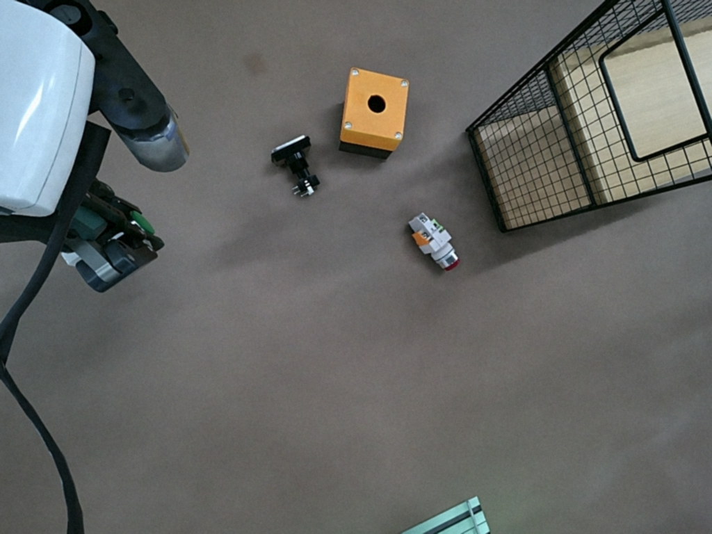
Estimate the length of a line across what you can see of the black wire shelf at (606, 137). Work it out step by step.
Physical size ≈ 16.6 cm
Opposite edges: (577, 25), (623, 202)
Size in the image = √((623 − 577)² + (202 − 25)²) = 183 px
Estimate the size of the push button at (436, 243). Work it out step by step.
Physical size ≈ 8.4 cm
Opposite edges: (415, 217), (454, 266)
Size in the image = √((454 − 415)² + (266 − 217)²) = 63 px
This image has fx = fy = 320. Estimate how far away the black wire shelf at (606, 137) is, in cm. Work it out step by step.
Depth = focal length × physical size / size in the image = 320 × 16.6 / 183 = 29.0 cm
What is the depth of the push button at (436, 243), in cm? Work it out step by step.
Depth = focal length × physical size / size in the image = 320 × 8.4 / 63 = 42.7 cm
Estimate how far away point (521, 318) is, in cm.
46.9
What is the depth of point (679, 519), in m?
0.49
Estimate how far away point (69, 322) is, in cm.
37.5
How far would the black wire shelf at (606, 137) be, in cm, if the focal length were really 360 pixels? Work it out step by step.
Depth = focal length × physical size / size in the image = 360 × 16.6 / 183 = 32.7 cm
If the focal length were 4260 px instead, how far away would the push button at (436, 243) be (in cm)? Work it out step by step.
Depth = focal length × physical size / size in the image = 4260 × 8.4 / 63 = 568.0 cm
